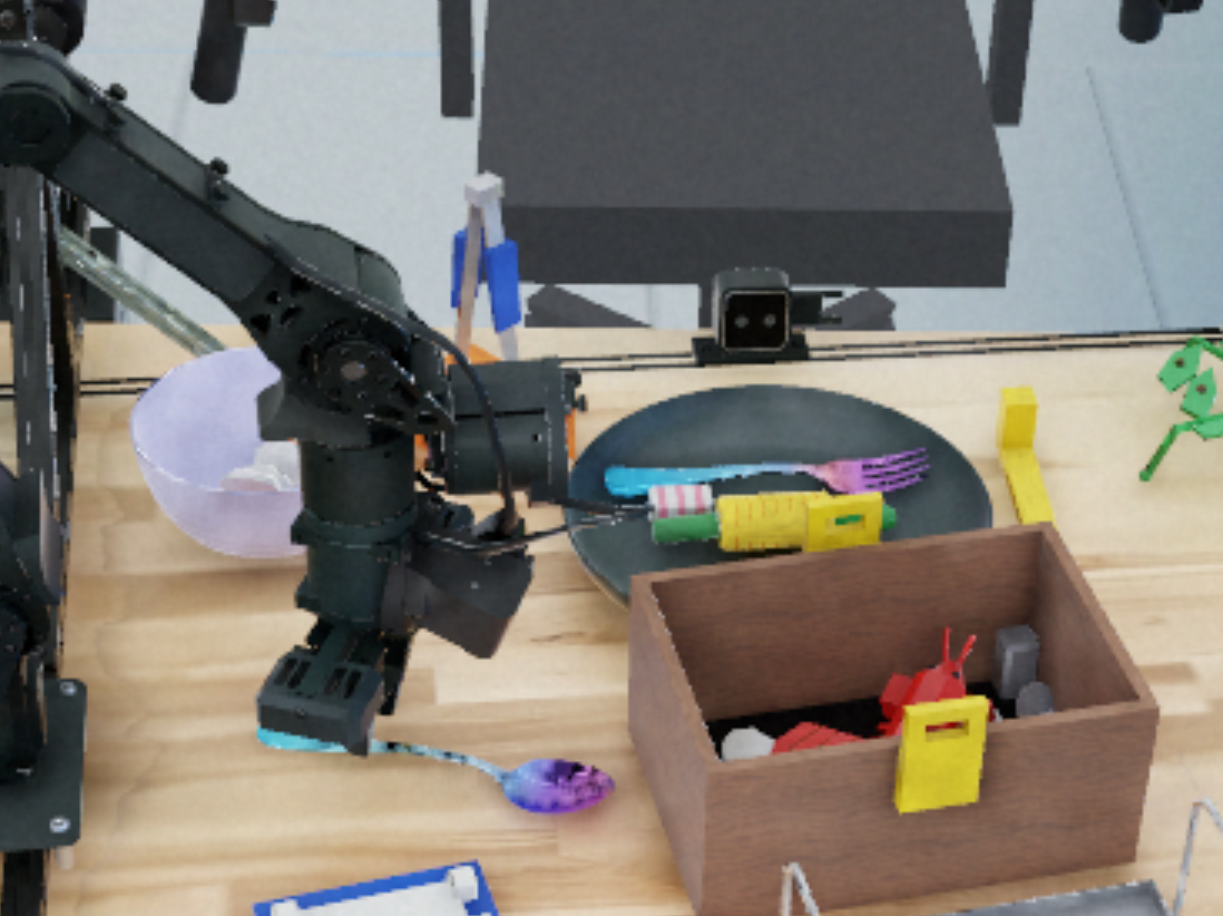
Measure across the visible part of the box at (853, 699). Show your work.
True size ≈ 26.4 cm
Edge pixels: (631, 735), (1132, 655)
Apparent size = sqrt((1132 - 631)^2 + (735 - 655)^2) = 507 px
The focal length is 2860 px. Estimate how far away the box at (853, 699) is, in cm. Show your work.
Depth = focal length * true size / apparent size = 2860 * 26.4 / 507 = 148.9 cm
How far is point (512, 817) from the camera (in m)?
1.49
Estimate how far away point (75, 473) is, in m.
1.72
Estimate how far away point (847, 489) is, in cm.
171.6
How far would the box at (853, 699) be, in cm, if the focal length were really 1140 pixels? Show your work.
Depth = focal length * true size / apparent size = 1140 * 26.4 / 507 = 59.4 cm
